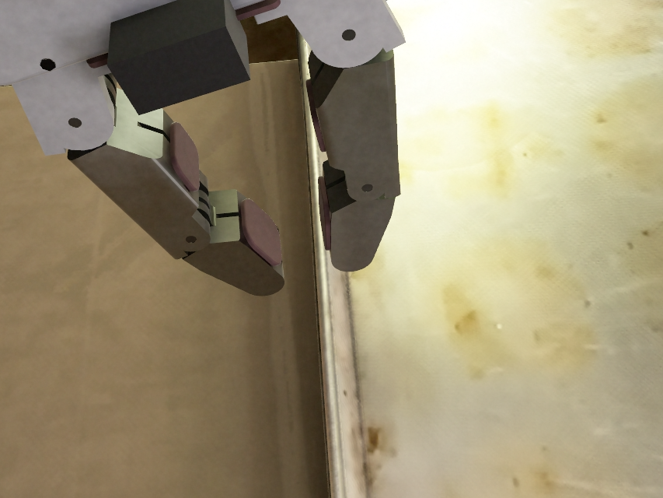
Give the 3D distance separating pixel <96, 209> and pixel <633, 438>. (in centimeters)

36.2 centimeters.

Can you tell how far pixel <193, 353> is from the camera in centimeters?

46.0 centimeters.

What is the distance between the camera and pixel <577, 113> in centimeters?

52.8 centimeters.

Compare the depth of pixel <443, 106> and pixel <485, 288>; which is closer to the camera?

Pixel <485, 288>.

